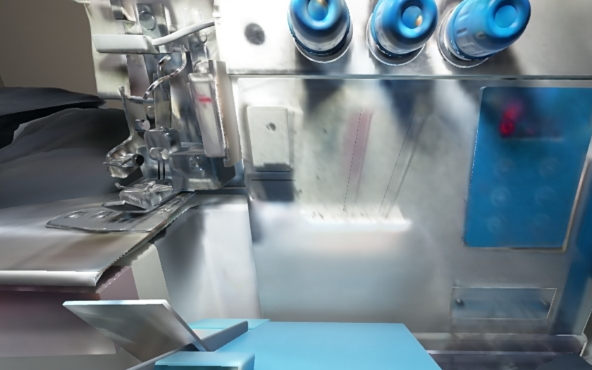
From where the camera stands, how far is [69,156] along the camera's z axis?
206mm

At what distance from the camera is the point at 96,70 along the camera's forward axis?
15.5 cm

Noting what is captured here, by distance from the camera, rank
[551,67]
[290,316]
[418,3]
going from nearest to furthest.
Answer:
[418,3] < [551,67] < [290,316]

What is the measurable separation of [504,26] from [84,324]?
0.169 m

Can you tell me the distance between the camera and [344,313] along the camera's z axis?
0.157 metres

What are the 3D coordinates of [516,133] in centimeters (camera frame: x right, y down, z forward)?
(10.0, -2.3, 10.5)

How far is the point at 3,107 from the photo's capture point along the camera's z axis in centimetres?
38.9

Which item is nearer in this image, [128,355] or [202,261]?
[128,355]

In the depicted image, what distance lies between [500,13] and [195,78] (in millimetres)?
113

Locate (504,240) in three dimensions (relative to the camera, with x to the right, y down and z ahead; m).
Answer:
(0.106, 0.029, 0.120)

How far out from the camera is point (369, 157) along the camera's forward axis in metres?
0.125

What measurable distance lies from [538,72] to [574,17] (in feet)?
0.081

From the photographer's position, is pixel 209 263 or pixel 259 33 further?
pixel 209 263

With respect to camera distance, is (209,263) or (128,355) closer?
(128,355)

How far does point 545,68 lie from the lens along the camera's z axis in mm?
99

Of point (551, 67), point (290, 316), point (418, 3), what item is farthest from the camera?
point (290, 316)

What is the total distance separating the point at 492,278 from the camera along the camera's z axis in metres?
0.129

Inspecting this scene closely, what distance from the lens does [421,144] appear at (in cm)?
11.7

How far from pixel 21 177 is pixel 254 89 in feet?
0.472

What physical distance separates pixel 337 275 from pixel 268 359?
0.209 feet

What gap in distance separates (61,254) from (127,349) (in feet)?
0.139

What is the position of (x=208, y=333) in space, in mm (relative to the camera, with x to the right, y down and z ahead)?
(-37, 69, 142)

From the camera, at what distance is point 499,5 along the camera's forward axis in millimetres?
68
